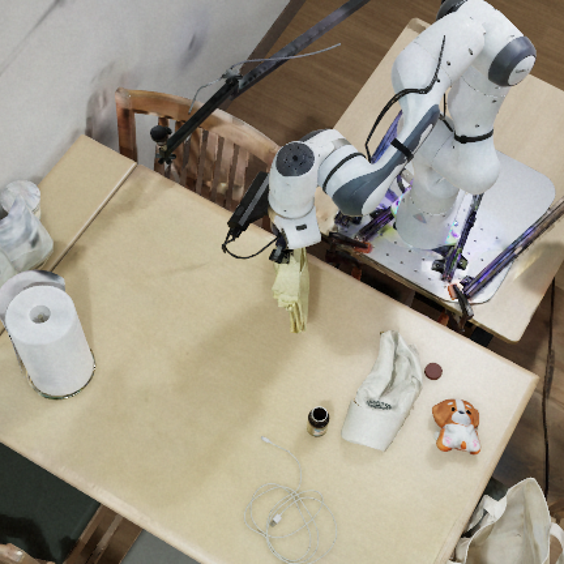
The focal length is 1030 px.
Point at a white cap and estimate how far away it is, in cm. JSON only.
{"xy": [397, 368], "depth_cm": 234.8}
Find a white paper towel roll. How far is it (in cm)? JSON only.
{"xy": [30, 321], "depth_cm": 207.3}
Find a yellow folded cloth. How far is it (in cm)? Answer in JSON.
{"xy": [289, 297], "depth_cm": 213.8}
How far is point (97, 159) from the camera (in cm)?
261.1
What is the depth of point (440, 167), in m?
2.237
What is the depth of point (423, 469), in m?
2.282
